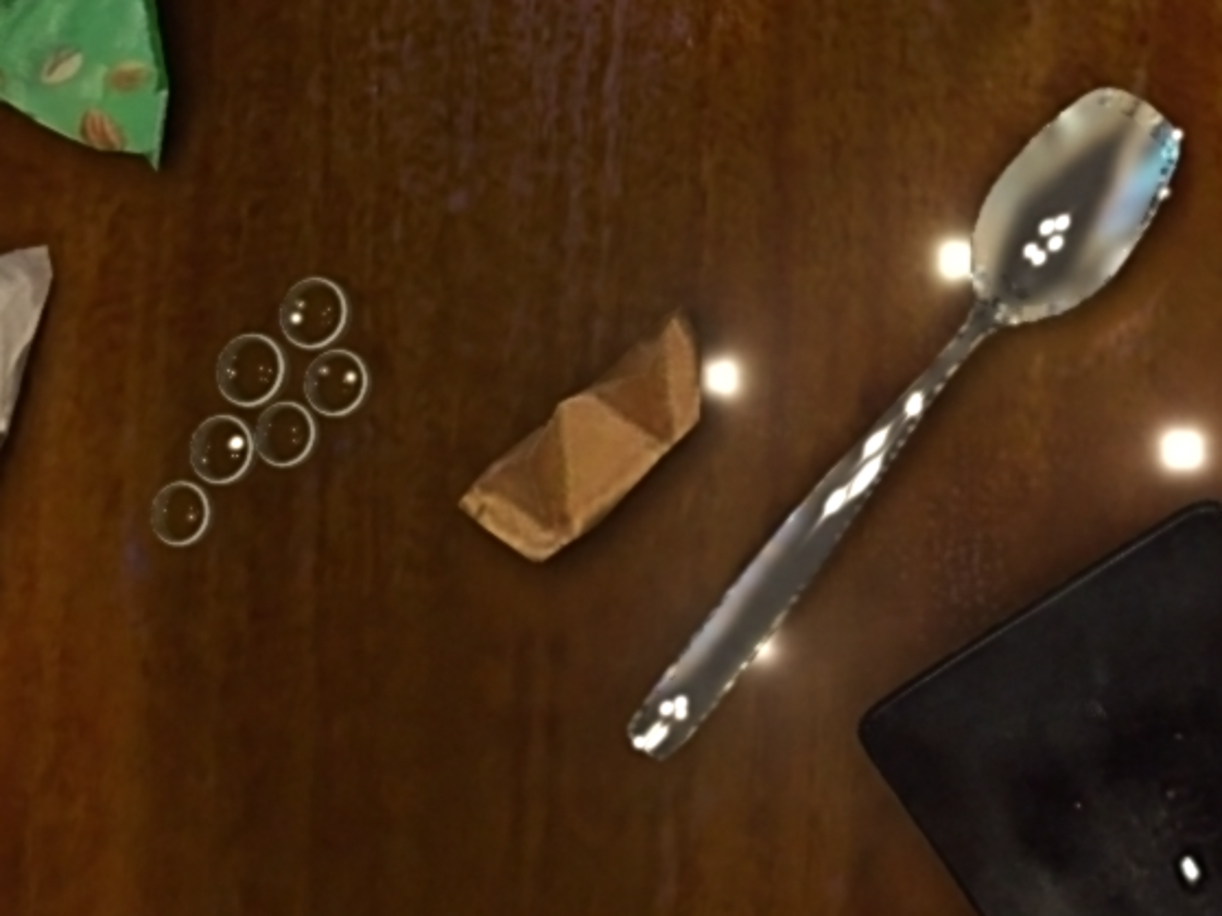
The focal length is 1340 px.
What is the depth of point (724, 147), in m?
0.371
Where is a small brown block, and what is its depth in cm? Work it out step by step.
Pixel: (567, 466)
Endpoints: (498, 535), (701, 353)
Size in the image = √((701 − 498)² + (535 − 353)²) = 273 px
True size ≈ 7.2 cm
Distance from the camera = focal length × true size / size in the image = 1340 × 7.2 / 273 = 35.3 cm
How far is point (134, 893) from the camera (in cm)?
37.3
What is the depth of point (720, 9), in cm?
37.6
